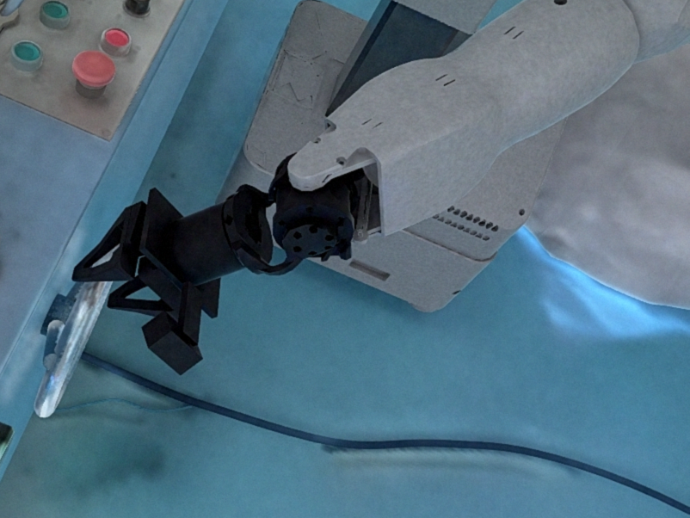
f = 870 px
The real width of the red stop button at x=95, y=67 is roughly 40 mm.
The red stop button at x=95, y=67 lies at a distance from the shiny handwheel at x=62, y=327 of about 243 mm.
